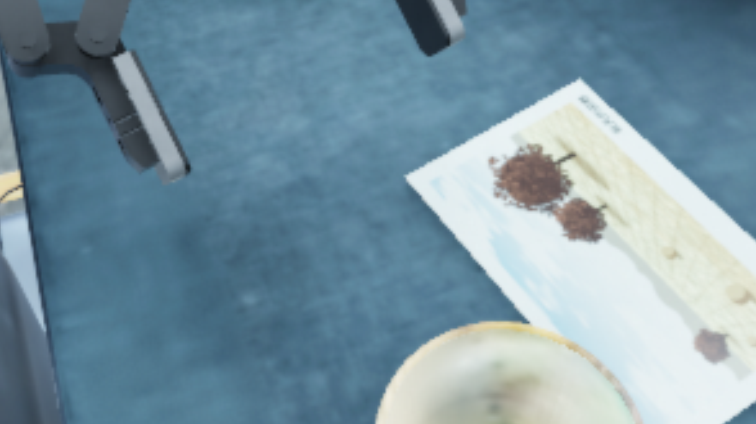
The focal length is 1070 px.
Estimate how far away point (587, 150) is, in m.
0.44
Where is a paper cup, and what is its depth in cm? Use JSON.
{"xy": [482, 412], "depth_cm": 34.0}
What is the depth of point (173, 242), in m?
0.42
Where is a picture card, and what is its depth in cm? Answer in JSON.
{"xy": [574, 227], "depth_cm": 41.4}
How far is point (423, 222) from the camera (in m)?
0.42
